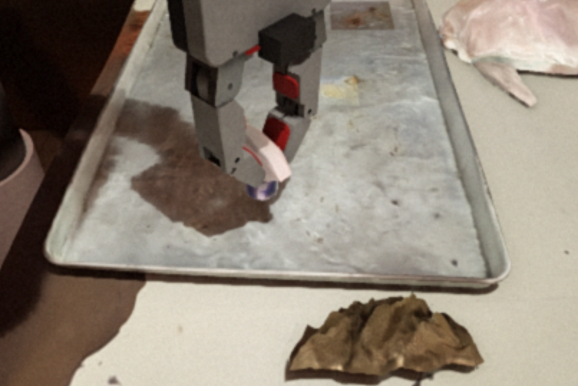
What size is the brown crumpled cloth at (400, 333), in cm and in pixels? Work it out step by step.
Actual size ≈ 14.5 cm
Edge pixels: (297, 343), (464, 328)
Size in the image = sqrt((464 - 297)^2 + (343 - 328)^2) = 168 px
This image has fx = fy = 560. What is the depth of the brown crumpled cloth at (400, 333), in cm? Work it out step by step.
Depth = focal length * actual size / size in the image = 560 * 14.5 / 168 = 48.3 cm
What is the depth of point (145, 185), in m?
0.658
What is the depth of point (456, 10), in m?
0.800
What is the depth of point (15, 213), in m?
0.758
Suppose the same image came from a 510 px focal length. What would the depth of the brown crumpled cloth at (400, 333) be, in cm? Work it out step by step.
Depth = focal length * actual size / size in the image = 510 * 14.5 / 168 = 44.0 cm
